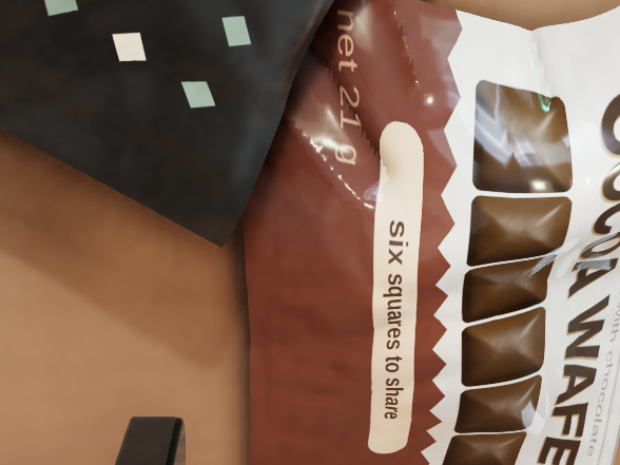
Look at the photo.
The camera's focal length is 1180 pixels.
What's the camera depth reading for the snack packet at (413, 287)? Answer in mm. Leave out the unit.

190

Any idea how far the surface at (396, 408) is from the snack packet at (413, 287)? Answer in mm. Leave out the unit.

24

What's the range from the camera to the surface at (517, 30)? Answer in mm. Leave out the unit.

200

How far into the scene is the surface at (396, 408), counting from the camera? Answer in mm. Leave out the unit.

201

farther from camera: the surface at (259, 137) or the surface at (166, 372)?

surface at (166, 372)

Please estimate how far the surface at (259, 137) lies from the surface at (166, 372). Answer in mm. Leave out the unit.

56

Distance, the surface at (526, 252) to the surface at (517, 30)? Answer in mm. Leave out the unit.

41

